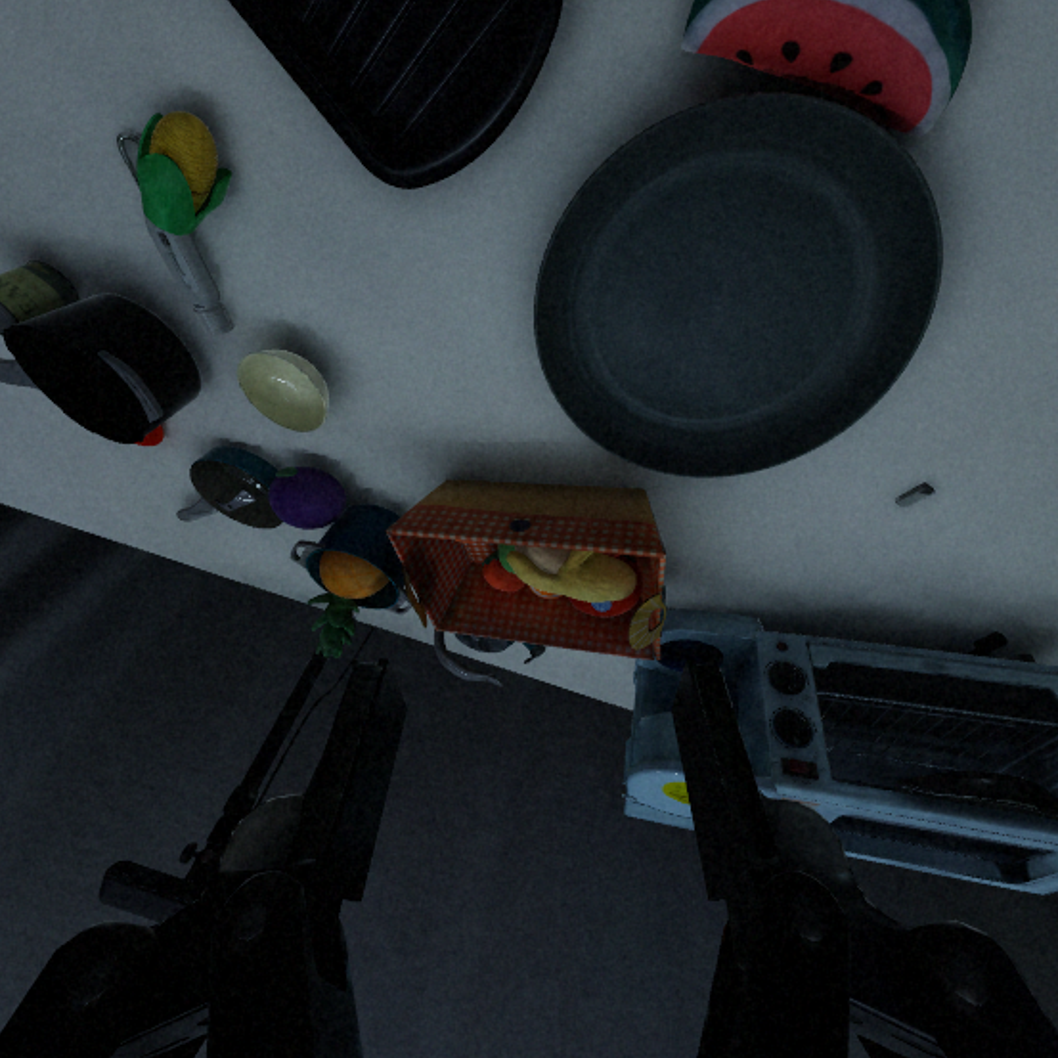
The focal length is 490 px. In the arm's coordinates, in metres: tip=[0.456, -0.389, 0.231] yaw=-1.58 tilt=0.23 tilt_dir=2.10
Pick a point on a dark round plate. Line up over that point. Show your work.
Dark round plate: pixel (712, 291)
Going straight down, the gripper lands at: (637, 231)
Gap right in the picture ≈ 0.057 m
Gap up in the picture ≈ -0.034 m
Picture right, in the arm's axes = (cos(yaw), sin(yaw)) = (cos(-1.58), sin(-1.58)) = (-0.009, -1.000)
Picture up, in the arm's axes = (-sin(yaw), cos(yaw)) = (1.000, -0.009)
Move = gap right × picture right + gap up × picture up = 0.057 × (-0.009, -1.000) + (-0.034) × (1.000, -0.009) = (-0.035, -0.057) m
Goal = tip + move = (0.456, -0.389) + (-0.035, -0.057) = (0.421, -0.446) m
Length of the move = √((-0.035)² + (-0.057)²) = 0.067 m
Lined up to begin with (within 0.02 m)? 0.067 ≥ 0.02, so no
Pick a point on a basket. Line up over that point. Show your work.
Basket: pixel (515, 523)
Going straight down, the gripper lands at: (637, 231)
Gap right in the picture ≈ -0.078 m
Gap up in the picture ≈ -0.227 m
Picture right, in the arm's axes = (cos(yaw), sin(yaw)) = (cos(-1.58), sin(-1.58)) = (-0.009, -1.000)
Picture up, in the arm's axes = (-sin(yaw), cos(yaw)) = (1.000, -0.009)
Move = gap right × picture right + gap up × picture up = -0.078 × (-0.009, -1.000) + (-0.227) × (1.000, -0.009) = (-0.226, 0.080) m
Goal = tip + move = (0.456, -0.389) + (-0.226, 0.080) = (0.230, -0.309) m
Length of the move = √((-0.226)² + 0.080²) = 0.240 m
Lined up to begin with (within 0.02 m)? 0.240 ≥ 0.02, so no
